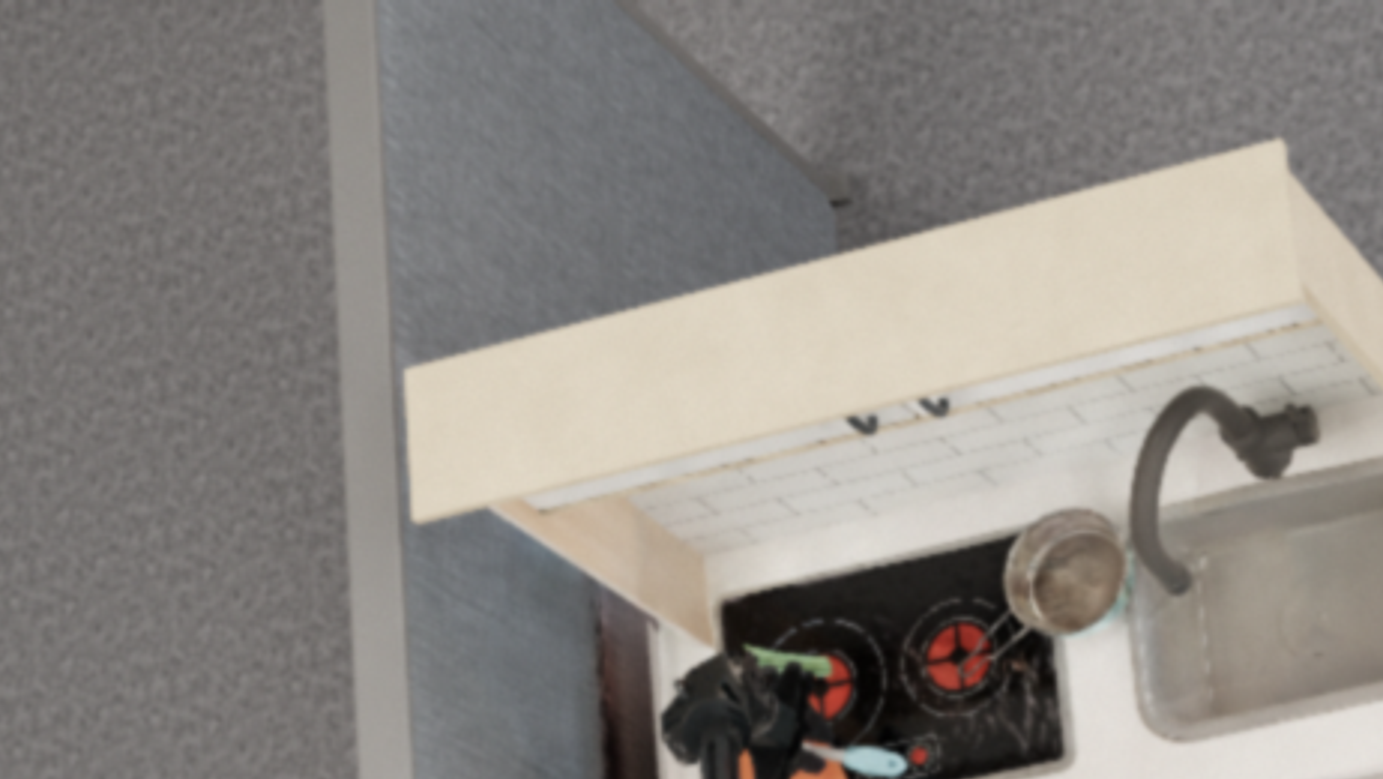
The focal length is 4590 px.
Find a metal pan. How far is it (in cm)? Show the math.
Pixel: (1082, 585)
Edges: (1002, 582), (1104, 627)
Size in pixels = √((1104 - 1002)² + (627 - 582)²) = 111 px
Actual size ≈ 8.5 cm
Distance from the camera = focal length × actual size / size in pixels = 4590 × 8.5 / 111 = 351.5 cm
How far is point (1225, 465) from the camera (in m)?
3.37
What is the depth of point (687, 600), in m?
3.48
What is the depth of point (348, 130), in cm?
345.9
